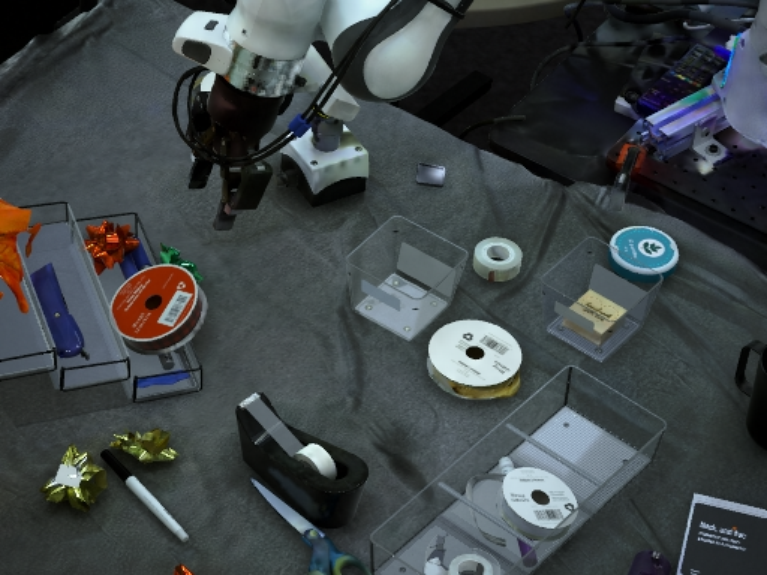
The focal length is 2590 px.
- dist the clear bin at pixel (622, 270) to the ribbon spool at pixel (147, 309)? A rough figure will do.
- Roughly 0.5 m.
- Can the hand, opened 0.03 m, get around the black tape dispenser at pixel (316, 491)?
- Nope.
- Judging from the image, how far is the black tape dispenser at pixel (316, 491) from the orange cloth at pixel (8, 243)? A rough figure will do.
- Roughly 0.4 m.
